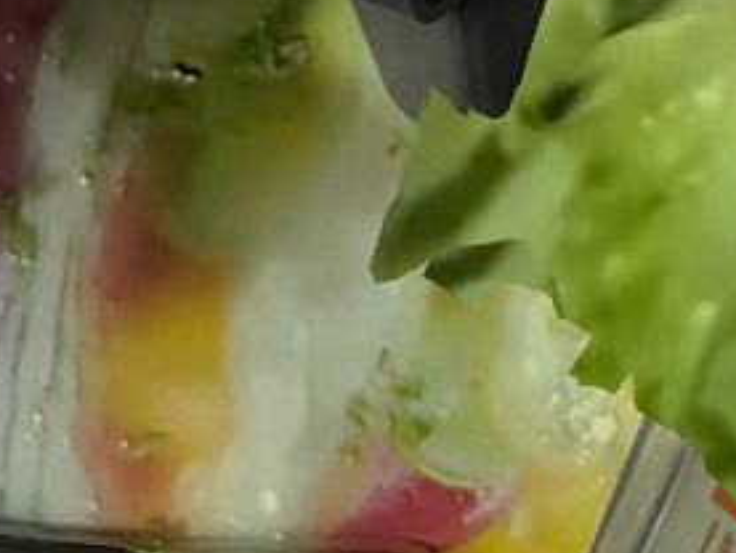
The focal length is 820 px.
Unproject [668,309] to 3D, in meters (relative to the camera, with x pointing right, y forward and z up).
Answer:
(0.035, 0.090, -0.003)

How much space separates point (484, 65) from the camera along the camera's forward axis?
86 millimetres

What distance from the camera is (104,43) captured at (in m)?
0.264

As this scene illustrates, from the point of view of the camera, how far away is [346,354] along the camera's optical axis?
0.896 ft

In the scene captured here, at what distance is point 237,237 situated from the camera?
0.269 metres

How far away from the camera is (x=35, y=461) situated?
269 millimetres

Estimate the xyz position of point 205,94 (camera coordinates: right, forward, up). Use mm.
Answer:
(-54, 266, 61)

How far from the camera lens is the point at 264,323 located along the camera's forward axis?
271mm

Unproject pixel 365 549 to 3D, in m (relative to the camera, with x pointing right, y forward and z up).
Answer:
(-0.002, 0.277, -0.095)

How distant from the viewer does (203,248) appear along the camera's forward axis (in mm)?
269

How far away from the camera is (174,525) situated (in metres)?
0.273

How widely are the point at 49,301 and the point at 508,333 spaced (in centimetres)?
15.8

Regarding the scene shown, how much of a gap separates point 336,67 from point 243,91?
3.1cm

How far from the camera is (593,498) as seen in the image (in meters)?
0.280
